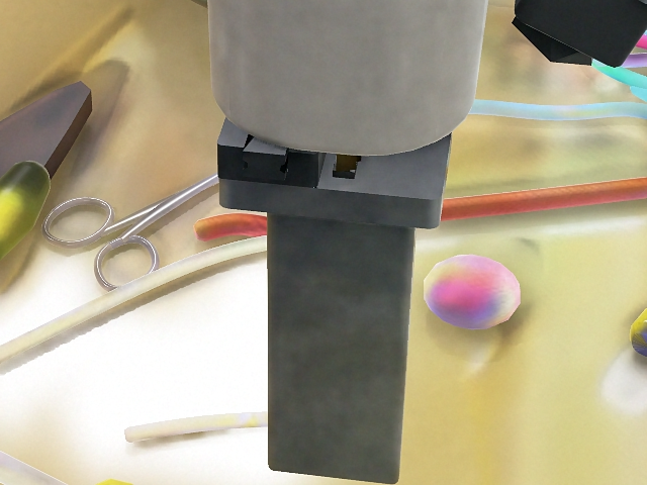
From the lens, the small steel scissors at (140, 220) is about 705 mm away.
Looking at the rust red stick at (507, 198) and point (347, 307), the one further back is the rust red stick at (507, 198).
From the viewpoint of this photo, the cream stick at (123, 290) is 670 mm away.
